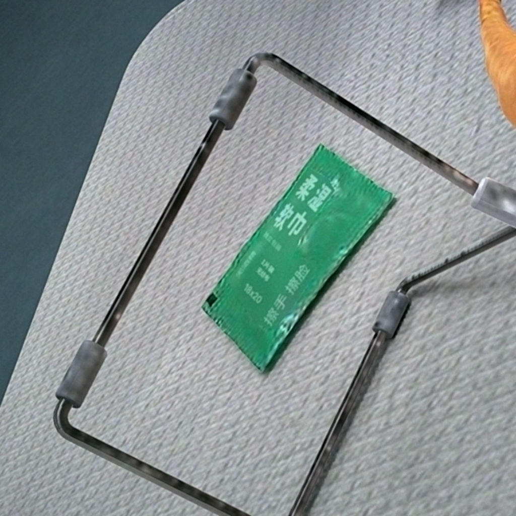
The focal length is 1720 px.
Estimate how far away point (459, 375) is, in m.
0.643
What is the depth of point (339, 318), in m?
0.734
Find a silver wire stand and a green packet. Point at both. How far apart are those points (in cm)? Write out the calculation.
Silver wire stand: at (82, 374), depth ~ 52.6 cm
Green packet: at (317, 235), depth ~ 77.6 cm
Difference across the image ~ 9.3 cm
Depth difference = 77.6 - 52.6 = 25.0 cm
Distance = sqrt(difference across the image**2 + depth difference**2) = sqrt(9.3**2 + 25.0**2) = 26.7 cm
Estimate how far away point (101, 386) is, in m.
0.878
